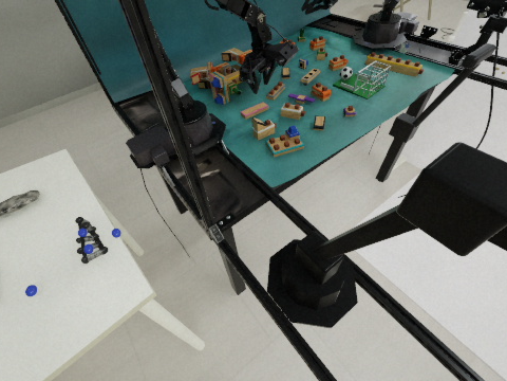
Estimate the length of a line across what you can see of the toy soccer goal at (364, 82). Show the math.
Actual size ≈ 10.0 cm
Edge pixels: (359, 71), (372, 96)
Size in pixels = √((372 − 359)² + (96 − 71)²) = 28 px
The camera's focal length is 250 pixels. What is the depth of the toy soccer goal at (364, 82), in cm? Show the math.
Distance = focal length × actual size ÷ size in pixels = 250 × 10.0 ÷ 28 = 89.3 cm
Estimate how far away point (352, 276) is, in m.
0.465
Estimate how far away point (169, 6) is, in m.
0.917
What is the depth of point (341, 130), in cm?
76.9
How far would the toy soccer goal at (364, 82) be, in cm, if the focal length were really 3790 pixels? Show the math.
Distance = focal length × actual size ÷ size in pixels = 3790 × 10.0 ÷ 28 = 1353.6 cm
